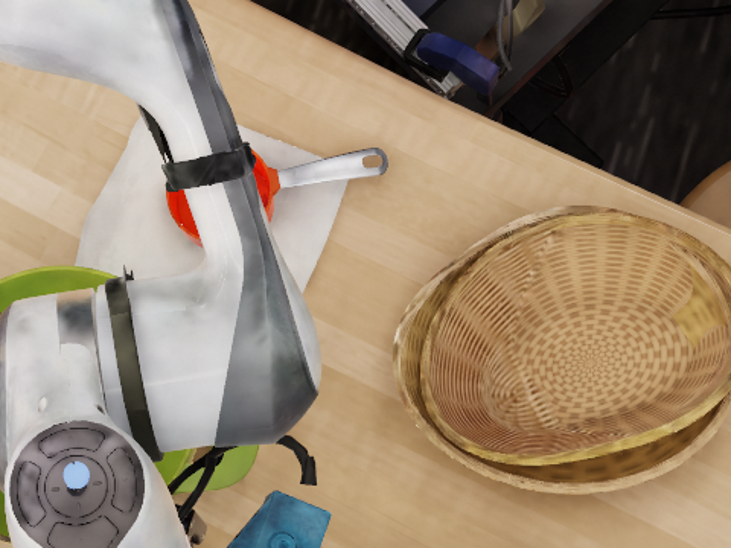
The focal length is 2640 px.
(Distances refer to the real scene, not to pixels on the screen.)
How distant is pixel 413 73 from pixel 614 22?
0.739 meters

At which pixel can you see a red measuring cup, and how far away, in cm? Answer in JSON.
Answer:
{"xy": [294, 177], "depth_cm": 179.3}

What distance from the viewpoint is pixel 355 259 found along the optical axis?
1.816 m

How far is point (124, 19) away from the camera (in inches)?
54.37

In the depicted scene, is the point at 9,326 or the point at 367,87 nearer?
the point at 9,326

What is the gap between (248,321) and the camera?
4.583ft

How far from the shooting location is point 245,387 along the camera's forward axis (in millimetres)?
1398

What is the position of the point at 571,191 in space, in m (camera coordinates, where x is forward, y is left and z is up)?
(1.818, -0.142, 0.057)

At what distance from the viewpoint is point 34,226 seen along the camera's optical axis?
1.834 m

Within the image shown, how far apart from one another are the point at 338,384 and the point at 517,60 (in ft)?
1.228

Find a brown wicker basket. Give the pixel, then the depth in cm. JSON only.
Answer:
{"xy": [561, 289], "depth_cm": 178.1}

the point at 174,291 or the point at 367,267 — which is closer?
the point at 174,291

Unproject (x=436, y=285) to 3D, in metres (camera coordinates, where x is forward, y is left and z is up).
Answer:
(1.752, -0.047, -0.008)

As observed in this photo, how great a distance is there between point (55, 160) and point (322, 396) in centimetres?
25.2

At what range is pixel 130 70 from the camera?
4.549 feet

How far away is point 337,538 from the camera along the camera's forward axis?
1.772 m

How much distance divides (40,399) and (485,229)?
51.8 cm

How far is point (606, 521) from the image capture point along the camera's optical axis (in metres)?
1.765

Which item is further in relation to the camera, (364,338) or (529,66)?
(529,66)
